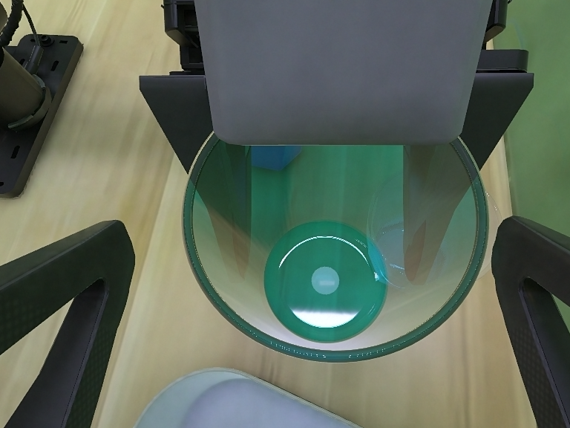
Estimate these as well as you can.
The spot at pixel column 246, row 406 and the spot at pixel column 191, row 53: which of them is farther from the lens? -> the spot at pixel column 246, row 406
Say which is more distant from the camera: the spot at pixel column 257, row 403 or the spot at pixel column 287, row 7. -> the spot at pixel column 257, row 403
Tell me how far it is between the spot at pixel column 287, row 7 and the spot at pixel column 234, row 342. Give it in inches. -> ~11.5 inches
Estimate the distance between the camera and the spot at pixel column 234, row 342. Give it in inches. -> ~11.8 inches
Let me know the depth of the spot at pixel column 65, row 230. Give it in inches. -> ~13.8 inches
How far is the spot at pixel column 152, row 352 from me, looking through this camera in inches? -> ~11.9 inches
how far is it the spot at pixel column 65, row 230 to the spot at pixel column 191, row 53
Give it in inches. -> ~11.4 inches
